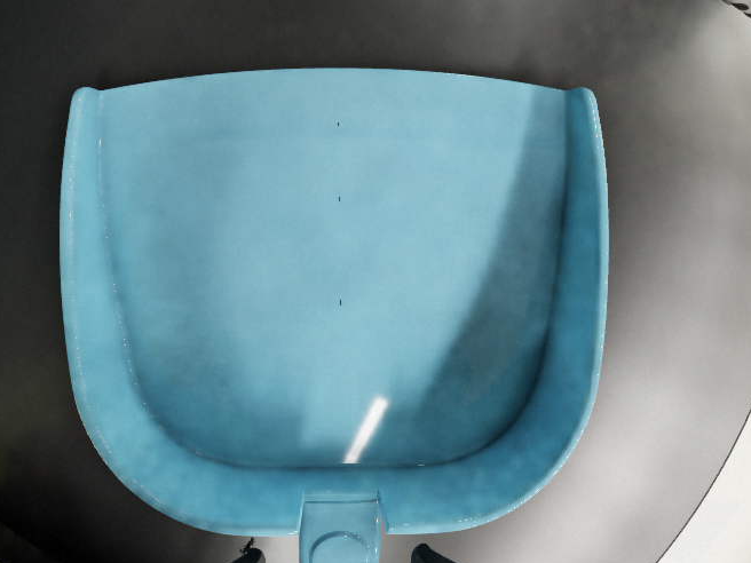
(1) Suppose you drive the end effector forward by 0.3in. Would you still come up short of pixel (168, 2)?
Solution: yes
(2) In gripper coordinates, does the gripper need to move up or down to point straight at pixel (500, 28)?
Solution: up
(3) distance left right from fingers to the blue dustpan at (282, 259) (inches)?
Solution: 0.6in to the left
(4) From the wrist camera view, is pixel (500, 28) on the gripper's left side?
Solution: no
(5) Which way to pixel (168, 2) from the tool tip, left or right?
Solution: left
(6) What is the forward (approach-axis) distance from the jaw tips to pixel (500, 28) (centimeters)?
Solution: approximately 1.9cm
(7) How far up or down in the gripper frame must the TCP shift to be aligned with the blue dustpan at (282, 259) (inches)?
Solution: 3.5in up
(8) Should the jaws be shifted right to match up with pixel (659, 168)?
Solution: yes
